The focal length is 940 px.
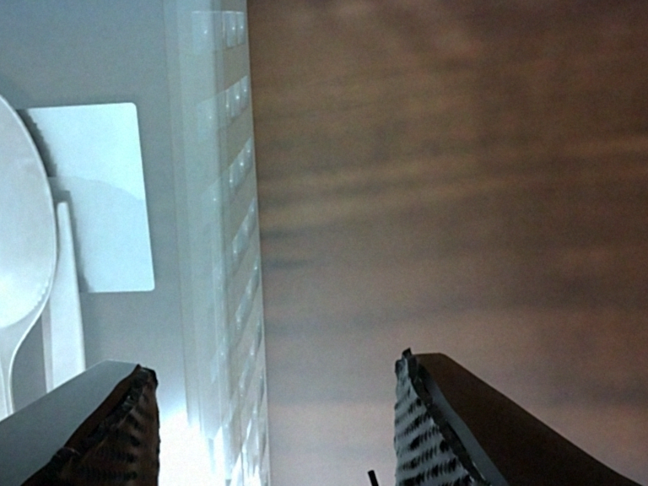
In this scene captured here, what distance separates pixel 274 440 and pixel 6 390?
0.068m

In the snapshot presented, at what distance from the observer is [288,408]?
234 millimetres

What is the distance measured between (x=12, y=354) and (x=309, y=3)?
0.109 meters

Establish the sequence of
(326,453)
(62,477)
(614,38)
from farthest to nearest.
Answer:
(326,453), (614,38), (62,477)

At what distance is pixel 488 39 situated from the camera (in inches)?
8.21

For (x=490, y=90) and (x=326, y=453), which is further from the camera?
(x=326, y=453)

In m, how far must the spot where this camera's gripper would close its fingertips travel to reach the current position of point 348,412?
0.144

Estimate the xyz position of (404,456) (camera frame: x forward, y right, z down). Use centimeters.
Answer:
(8.4, 0.7, 1.9)

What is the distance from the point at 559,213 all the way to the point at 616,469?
6.5 cm

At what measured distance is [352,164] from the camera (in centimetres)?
21.8

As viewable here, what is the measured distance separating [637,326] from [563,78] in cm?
6.1

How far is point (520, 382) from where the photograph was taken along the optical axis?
0.746 ft

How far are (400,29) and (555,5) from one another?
34 millimetres

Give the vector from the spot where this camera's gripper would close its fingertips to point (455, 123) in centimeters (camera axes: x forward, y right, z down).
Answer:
(12.2, 3.4, -4.4)

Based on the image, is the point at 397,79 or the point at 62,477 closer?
the point at 62,477

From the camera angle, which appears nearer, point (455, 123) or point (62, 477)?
point (62, 477)

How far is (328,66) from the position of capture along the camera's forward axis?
8.38 inches

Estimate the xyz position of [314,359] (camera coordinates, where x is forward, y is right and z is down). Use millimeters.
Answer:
(230, -2, 28)

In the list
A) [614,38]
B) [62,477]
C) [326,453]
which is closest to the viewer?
[62,477]

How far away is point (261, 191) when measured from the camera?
221 mm

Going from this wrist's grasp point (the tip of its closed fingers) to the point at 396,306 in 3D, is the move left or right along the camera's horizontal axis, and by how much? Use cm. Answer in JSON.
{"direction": "right", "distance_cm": 2.2}

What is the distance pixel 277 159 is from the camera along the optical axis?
21.9 centimetres

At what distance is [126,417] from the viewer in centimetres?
7.1

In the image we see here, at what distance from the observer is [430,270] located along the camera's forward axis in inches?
8.76

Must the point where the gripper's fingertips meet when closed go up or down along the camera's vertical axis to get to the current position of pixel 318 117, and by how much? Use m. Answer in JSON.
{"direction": "up", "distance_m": 0.045}

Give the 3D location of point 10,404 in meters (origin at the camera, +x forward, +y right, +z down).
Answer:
(0.226, -0.077, 0.039)

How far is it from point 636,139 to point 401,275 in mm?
61
